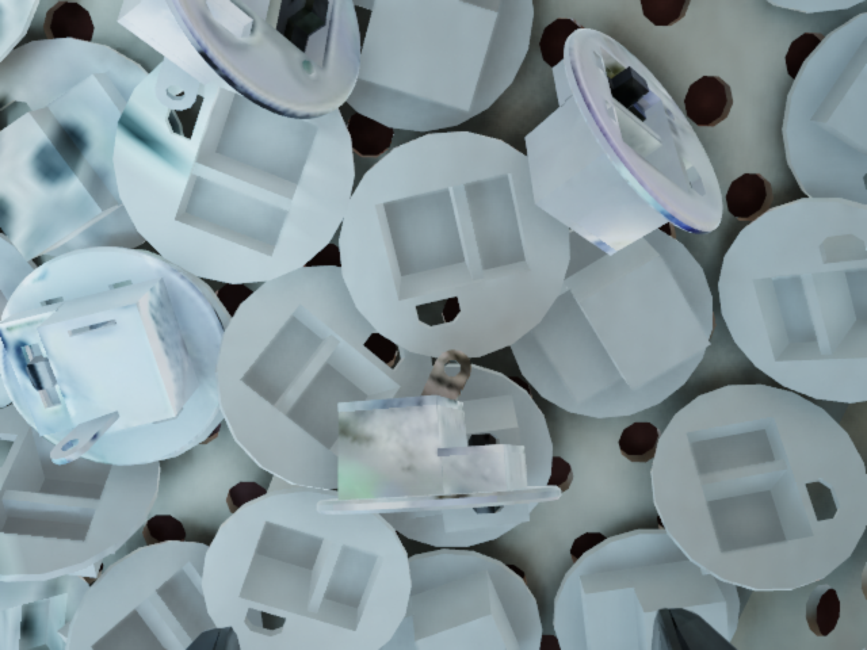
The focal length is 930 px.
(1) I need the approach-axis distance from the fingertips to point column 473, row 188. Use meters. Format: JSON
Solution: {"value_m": 0.062}
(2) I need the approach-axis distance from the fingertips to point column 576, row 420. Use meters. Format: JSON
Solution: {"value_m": 0.066}
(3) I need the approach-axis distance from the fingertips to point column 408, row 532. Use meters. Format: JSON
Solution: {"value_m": 0.058}
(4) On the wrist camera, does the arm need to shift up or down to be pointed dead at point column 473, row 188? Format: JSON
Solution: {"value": "up"}
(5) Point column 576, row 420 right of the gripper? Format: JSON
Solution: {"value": true}
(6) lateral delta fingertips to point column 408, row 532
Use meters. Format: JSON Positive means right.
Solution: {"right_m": -0.004}
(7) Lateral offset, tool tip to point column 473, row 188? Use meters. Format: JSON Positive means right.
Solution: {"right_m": 0.007}
